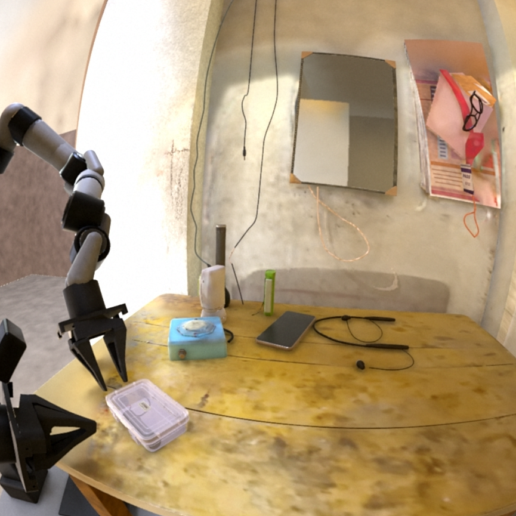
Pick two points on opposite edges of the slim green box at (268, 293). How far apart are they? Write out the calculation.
Actual size ≈ 9.8 cm
Edges: (263, 310), (275, 272)
Size in pixels = sqrt((275 - 263)^2 + (310 - 272)^2) = 40 px
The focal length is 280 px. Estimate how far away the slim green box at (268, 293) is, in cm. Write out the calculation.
Depth = focal length * actual size / size in pixels = 280 * 9.8 / 40 = 68.6 cm
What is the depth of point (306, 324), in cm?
59.7
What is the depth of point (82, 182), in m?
0.404
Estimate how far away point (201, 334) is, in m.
0.465
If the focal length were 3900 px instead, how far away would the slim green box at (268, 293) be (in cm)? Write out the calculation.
Depth = focal length * actual size / size in pixels = 3900 * 9.8 / 40 = 955.5 cm
